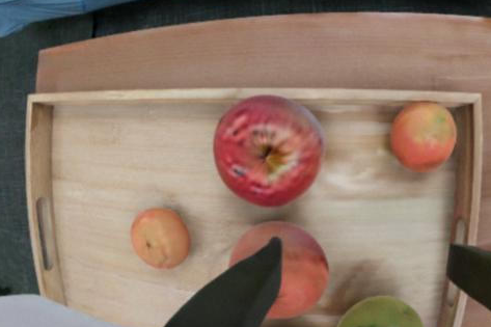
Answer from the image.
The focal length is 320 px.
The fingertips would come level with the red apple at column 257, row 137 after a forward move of 1.7 inches.
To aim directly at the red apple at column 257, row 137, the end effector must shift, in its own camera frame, up.
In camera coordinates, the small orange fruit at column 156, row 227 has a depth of 8.8 inches.
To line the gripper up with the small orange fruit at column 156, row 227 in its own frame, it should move 5.6 inches to the left and 0.6 inches down.
